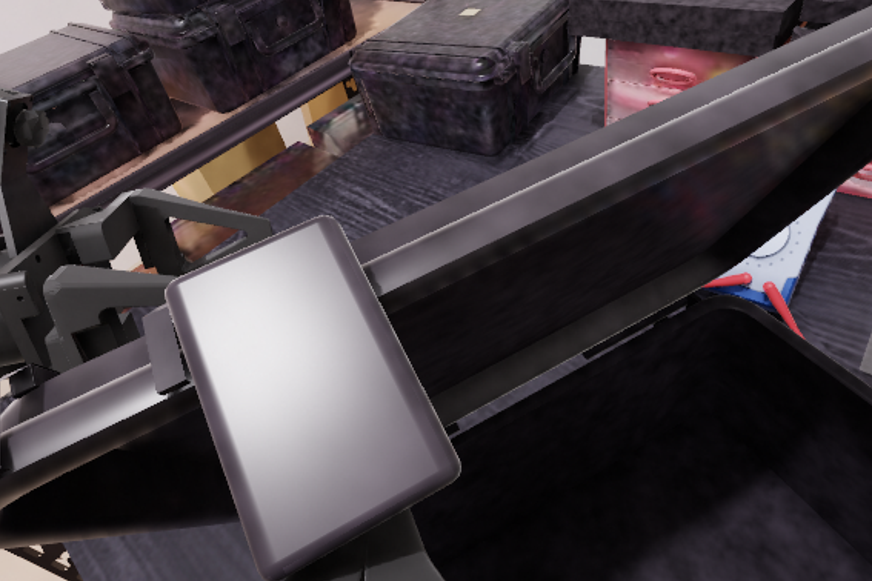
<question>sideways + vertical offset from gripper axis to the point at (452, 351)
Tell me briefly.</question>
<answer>Move the gripper 2.1cm right and 2.7cm down.</answer>
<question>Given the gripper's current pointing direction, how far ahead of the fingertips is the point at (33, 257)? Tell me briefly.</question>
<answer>Roughly 15.2cm ahead of the tips.</answer>
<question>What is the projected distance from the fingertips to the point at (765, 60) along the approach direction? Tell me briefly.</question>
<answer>3.3cm in the pointing direction.</answer>
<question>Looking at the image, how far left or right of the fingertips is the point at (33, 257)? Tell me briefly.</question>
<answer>Best guess: 16.4cm left.</answer>
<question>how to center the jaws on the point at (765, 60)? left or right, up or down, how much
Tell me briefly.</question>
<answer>8.0cm right and 7.6cm up, then it's aligned.</answer>
